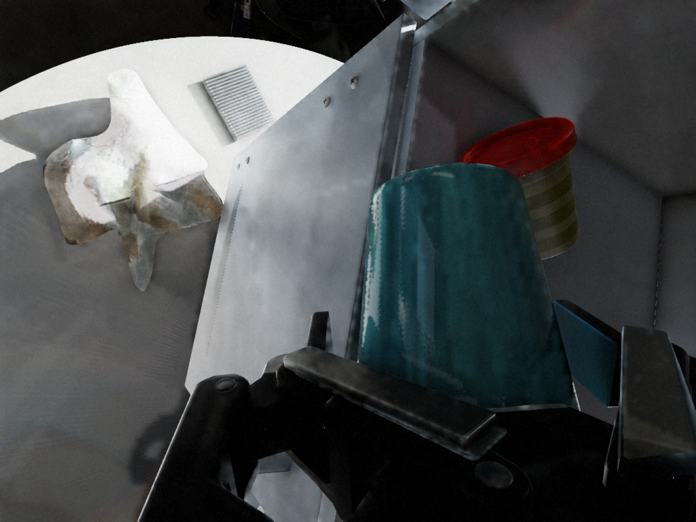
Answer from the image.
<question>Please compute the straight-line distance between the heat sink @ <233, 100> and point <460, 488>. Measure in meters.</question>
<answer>0.515 meters</answer>
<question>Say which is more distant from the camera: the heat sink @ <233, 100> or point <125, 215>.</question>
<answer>the heat sink @ <233, 100></answer>
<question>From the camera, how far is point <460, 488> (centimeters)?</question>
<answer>6.1 centimeters</answer>
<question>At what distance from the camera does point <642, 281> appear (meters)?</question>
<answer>0.304 meters</answer>
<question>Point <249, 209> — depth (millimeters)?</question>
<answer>336 millimeters</answer>
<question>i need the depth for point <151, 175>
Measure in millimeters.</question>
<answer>389 millimeters</answer>
